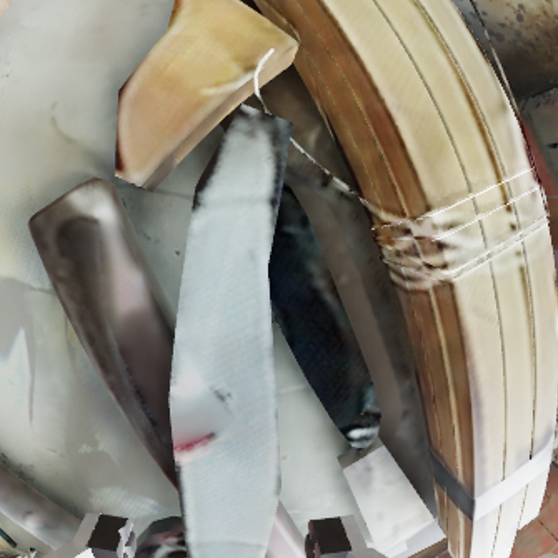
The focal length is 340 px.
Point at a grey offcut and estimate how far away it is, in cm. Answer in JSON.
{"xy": [390, 525], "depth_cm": 13.2}
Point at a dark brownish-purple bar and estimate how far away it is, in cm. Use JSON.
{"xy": [139, 340], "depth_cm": 10.0}
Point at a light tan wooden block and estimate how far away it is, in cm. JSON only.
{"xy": [207, 17], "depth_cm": 8.7}
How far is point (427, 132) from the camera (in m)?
0.069
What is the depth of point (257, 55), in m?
0.090
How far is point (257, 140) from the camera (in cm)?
9.2
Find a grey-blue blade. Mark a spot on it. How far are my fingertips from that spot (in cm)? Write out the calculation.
Where the fingertips would meet: pixel (219, 532), depth ≈ 9.4 cm
Grey-blue blade: pixel (242, 438), depth ≈ 10.5 cm
Forward = object depth - fingertip depth = 10.5 - 9.4 = 1.1 cm
Right of the fingertips ≈ 0.7 cm
Down from the fingertips ≈ -3.2 cm
Straight-line distance = sqrt(forward^2 + right^2 + down^2) = sqrt(1.1^2 + 0.7^2 + (-3.2)^2) = 3.5 cm
